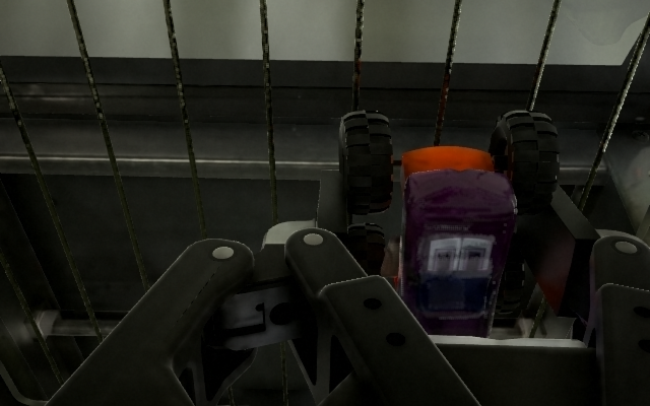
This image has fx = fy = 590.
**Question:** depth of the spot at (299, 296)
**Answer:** Roughly 11.8 centimetres.

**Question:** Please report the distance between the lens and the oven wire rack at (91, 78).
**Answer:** 15.7 centimetres from the camera.

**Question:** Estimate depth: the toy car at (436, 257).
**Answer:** It's 13.5 centimetres away.

